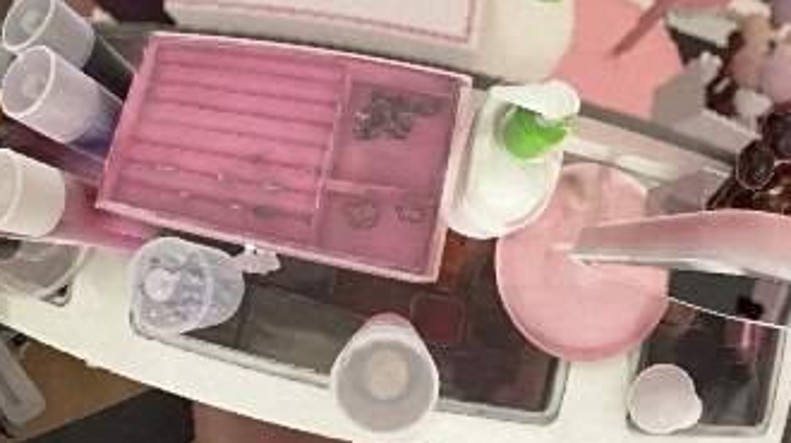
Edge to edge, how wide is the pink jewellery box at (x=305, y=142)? 16.0cm
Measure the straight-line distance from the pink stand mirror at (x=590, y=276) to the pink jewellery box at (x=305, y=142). 26.5cm
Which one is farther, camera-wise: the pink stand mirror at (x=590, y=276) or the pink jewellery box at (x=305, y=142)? the pink stand mirror
